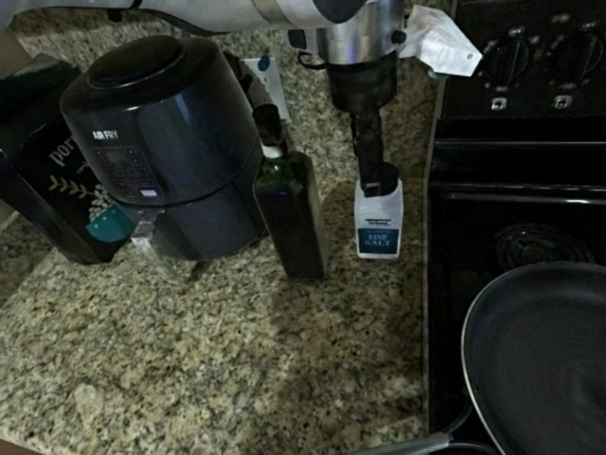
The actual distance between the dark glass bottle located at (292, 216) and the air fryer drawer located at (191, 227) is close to 205mm.
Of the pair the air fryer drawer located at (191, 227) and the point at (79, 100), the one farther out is the air fryer drawer located at (191, 227).
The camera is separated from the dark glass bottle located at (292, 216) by 430mm.
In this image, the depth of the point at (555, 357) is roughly 362mm.
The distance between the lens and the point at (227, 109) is 482mm.
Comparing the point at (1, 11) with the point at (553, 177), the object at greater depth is the point at (553, 177).
